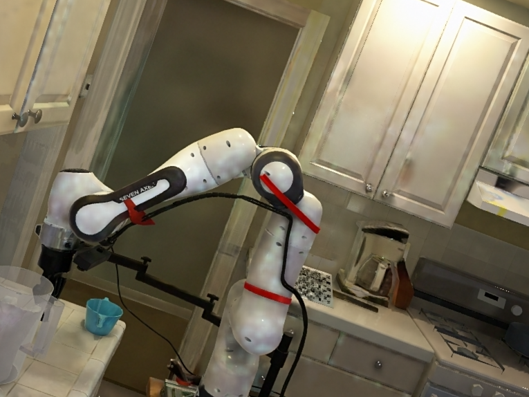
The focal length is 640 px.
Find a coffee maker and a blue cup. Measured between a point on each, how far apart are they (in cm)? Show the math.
Coffee maker: at (384, 243), depth ≈ 293.2 cm
Blue cup: at (104, 310), depth ≈ 169.5 cm
Difference across the image ≈ 102.5 cm
Depth difference = 293.2 − 169.5 = 123.7 cm
Distance = √(difference across the image² + depth difference²) = √(102.5² + 123.7²) = 160.6 cm
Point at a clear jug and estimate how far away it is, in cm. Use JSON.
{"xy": [19, 283], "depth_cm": 134.7}
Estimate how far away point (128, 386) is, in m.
3.258
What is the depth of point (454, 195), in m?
2.791
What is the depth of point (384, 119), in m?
2.745
